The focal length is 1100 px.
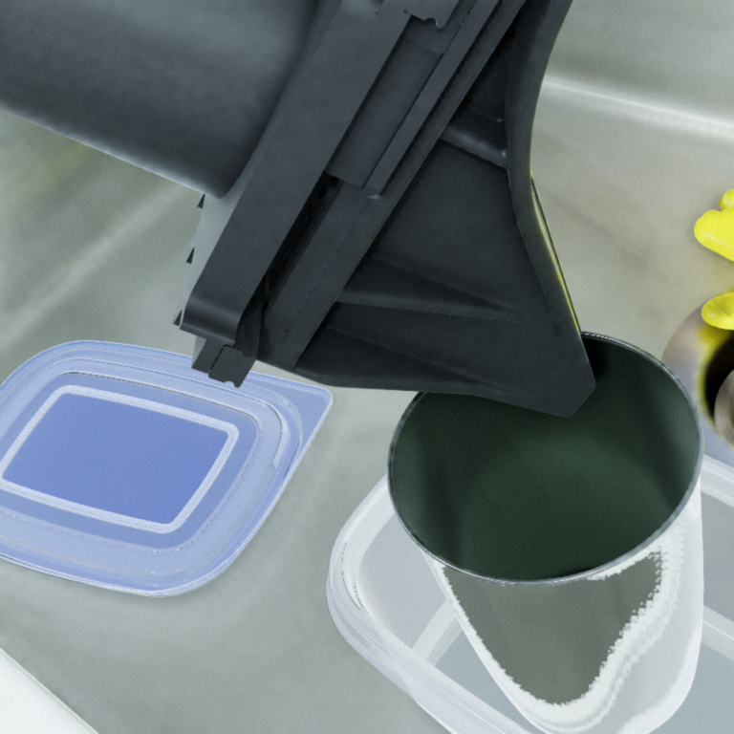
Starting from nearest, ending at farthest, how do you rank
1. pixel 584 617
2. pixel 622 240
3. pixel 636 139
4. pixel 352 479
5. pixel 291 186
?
pixel 291 186, pixel 584 617, pixel 352 479, pixel 622 240, pixel 636 139

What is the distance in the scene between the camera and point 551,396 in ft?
0.856

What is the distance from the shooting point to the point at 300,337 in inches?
8.71

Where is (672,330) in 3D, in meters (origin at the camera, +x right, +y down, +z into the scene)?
(0.130, -0.016, 0.470)

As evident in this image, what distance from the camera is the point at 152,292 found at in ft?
1.830

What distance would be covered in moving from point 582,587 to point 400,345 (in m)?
0.066

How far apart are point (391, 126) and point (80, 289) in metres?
0.415

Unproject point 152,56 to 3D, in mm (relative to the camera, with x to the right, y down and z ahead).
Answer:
(-35, -51, 181)

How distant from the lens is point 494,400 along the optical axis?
0.894 ft

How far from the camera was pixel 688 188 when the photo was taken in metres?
0.517

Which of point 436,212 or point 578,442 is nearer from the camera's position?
point 436,212

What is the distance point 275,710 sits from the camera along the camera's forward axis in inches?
15.21

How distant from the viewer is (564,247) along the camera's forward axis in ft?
1.693

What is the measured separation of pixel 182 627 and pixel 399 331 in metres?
0.219

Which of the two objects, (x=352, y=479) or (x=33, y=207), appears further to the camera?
(x=33, y=207)

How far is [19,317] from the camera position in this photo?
0.560 meters

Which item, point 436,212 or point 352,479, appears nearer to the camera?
point 436,212

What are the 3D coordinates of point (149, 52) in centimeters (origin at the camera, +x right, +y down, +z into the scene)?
(-3.6, -5.2, 18.1)

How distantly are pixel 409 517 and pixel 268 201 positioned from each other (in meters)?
0.089

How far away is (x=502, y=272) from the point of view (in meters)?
0.234

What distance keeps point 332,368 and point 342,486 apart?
223 millimetres

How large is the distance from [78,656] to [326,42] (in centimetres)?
31.5

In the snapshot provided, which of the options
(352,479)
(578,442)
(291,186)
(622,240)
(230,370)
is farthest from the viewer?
(622,240)
